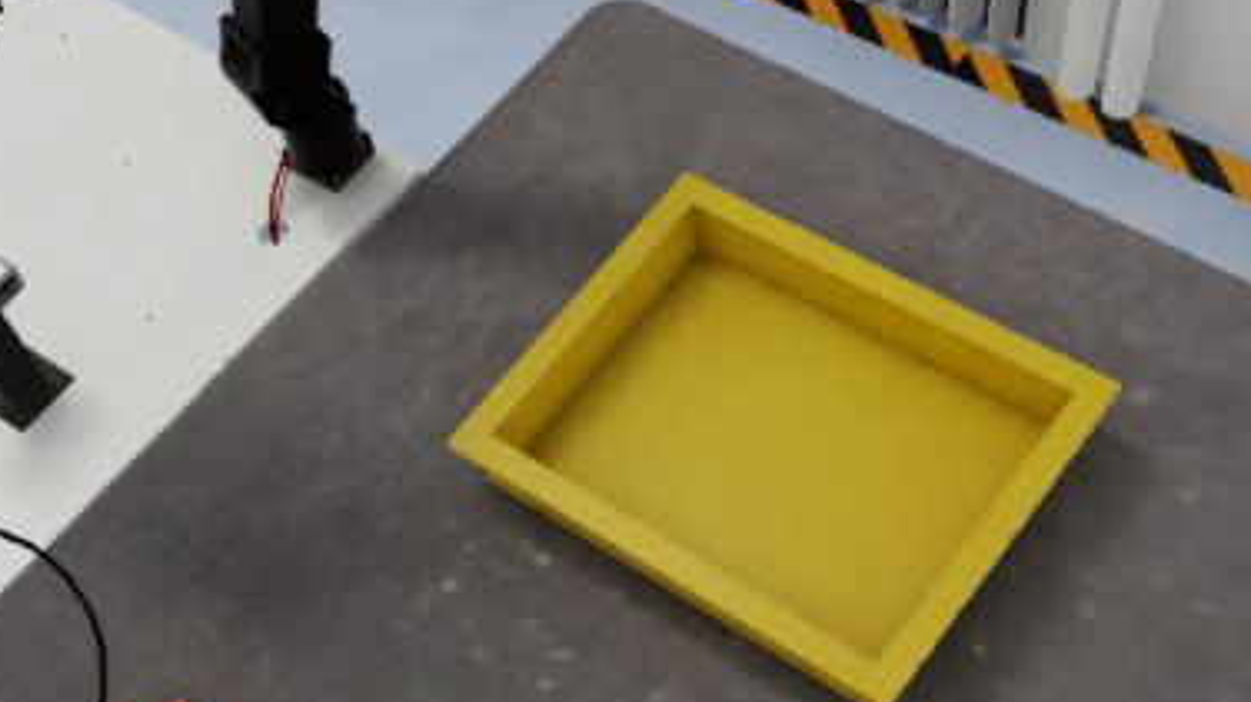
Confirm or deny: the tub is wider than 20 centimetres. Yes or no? Yes
